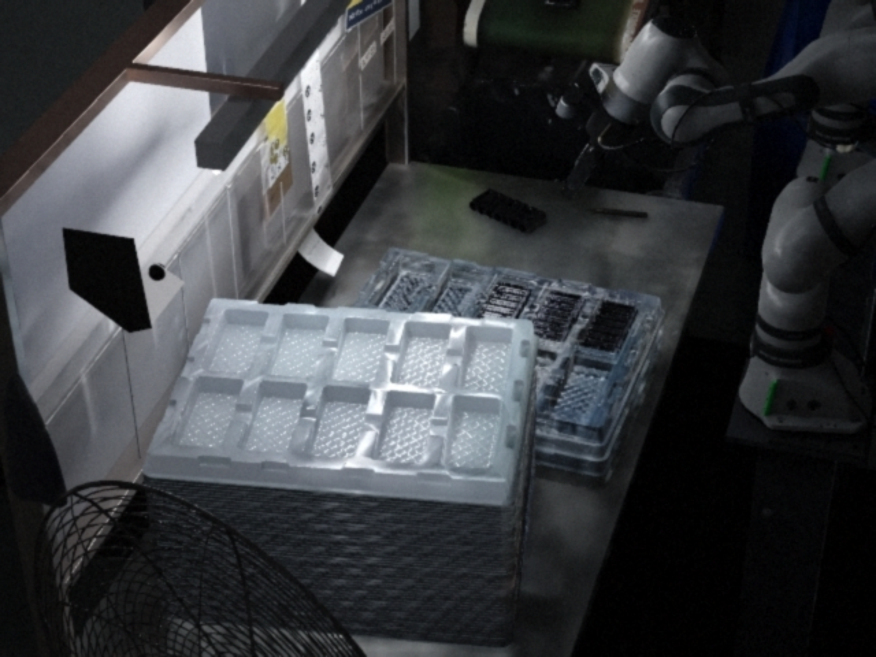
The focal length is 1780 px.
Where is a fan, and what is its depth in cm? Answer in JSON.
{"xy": [163, 575], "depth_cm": 196.5}
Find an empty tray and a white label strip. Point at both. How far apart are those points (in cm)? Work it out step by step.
Empty tray: pixel (232, 408), depth ≈ 265.5 cm
White label strip: pixel (318, 175), depth ≈ 325.0 cm
Difference in the image plane ≈ 40.8 cm
Depth difference = 325.0 - 265.5 = 59.5 cm
Straight-line distance = sqrt(difference in the image plane^2 + depth difference^2) = sqrt(40.8^2 + 59.5^2) = 72.1 cm
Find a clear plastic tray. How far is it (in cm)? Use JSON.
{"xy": [570, 378], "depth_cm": 302.5}
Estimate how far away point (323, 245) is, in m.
3.39
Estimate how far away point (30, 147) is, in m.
2.21
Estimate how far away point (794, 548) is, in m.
3.19
